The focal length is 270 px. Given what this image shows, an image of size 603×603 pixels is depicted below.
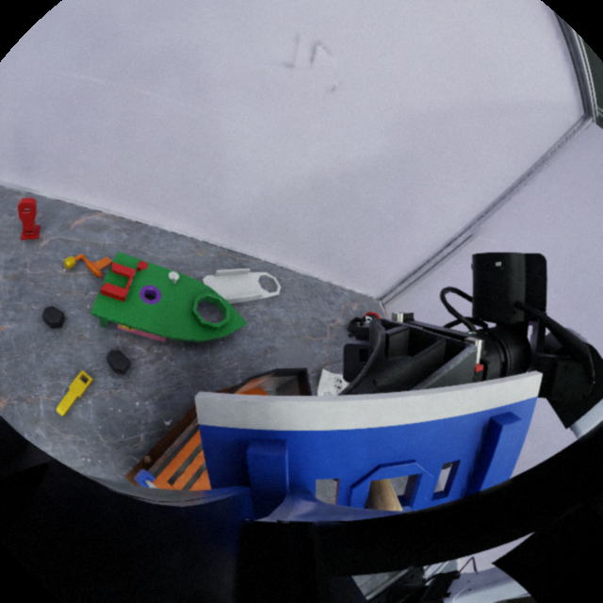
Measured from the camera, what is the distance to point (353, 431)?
0.064 meters

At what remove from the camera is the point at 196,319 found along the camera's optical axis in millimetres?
351

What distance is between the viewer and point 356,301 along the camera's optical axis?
724 mm

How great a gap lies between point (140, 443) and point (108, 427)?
4.4 cm

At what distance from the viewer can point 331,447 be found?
0.211ft

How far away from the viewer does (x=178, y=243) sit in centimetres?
46.3

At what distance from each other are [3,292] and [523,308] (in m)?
0.590

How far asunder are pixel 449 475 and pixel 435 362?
0.070 m

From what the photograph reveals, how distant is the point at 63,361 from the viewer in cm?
23.5

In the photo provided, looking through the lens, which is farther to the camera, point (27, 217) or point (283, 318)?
point (283, 318)

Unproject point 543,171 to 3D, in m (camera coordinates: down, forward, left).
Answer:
(-0.355, 0.447, -0.662)

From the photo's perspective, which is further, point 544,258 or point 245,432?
point 544,258

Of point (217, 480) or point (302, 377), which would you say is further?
point (302, 377)

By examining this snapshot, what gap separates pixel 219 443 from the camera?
0.064 metres

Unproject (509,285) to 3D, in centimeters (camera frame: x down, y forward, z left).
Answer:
(-1.3, 16.3, -16.3)

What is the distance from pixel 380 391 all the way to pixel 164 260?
1.413 ft

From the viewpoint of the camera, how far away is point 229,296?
1.527ft
